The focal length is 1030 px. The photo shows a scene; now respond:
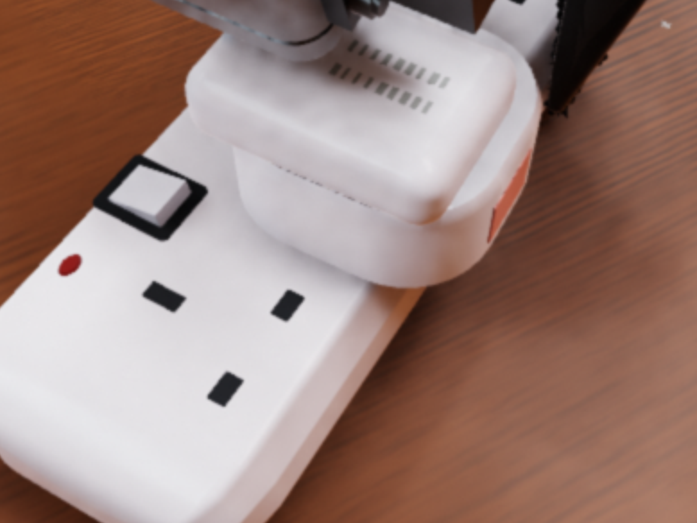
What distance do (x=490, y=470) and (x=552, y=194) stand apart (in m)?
0.08

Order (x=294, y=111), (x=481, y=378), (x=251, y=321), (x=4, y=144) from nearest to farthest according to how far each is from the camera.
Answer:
(x=294, y=111) < (x=251, y=321) < (x=481, y=378) < (x=4, y=144)

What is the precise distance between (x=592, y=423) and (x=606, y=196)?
6.5 cm

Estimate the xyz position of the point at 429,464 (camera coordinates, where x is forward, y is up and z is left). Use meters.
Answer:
(0.228, -0.046, -0.018)

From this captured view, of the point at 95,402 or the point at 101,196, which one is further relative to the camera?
the point at 101,196

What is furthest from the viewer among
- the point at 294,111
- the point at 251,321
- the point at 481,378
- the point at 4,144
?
the point at 4,144

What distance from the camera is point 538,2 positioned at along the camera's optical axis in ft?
0.85

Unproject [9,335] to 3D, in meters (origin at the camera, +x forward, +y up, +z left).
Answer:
(0.207, -0.015, 0.067)

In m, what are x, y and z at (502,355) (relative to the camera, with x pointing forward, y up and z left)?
(0.241, -0.022, -0.037)

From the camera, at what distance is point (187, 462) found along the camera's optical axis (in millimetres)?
192

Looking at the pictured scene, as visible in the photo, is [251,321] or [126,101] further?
[126,101]

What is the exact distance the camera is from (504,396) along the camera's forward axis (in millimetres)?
236

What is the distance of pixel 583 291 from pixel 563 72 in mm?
53

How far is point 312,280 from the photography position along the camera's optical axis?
213 millimetres

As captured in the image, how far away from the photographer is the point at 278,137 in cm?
18.8

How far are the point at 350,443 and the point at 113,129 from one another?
0.11m

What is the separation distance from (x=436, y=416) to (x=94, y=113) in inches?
5.05

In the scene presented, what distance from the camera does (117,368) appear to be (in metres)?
0.20

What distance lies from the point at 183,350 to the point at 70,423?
25mm

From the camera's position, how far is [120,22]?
30.4 centimetres

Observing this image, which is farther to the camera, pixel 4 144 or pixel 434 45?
pixel 4 144

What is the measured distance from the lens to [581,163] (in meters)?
0.27

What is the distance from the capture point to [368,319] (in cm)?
21.3
